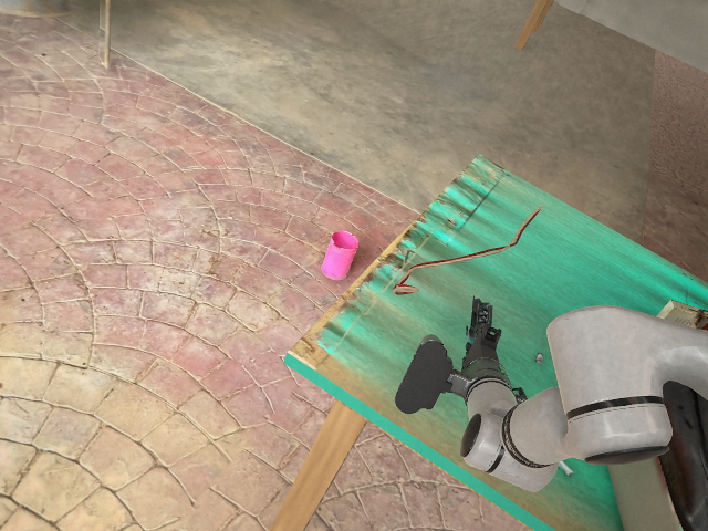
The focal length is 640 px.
What's the spatial distance between the spot at 687,350 and the pink cup near 345,250?
179.2 cm.
I need the actual distance from the spot at 335,263 to the spot at 690,362, not the on-screen one.
183.4 cm.
Going by depth from the camera, is the spot at 699,435 the nearer one relative to the pink cup near 345,250?
Yep.
If you stretched a string from the spot at 699,435 straight to the spot at 636,499, how long would it be?
12.0 cm.
Which is further off, the spot at 636,499 or the spot at 351,416?
The spot at 351,416.
the spot at 687,350 or the spot at 335,263 nearer to camera
The spot at 687,350.
Length of the straight line joining the spot at 599,420 and the spot at 351,416?
65.9 cm.
Give me the depth of the spot at 599,420.
43.8 cm.
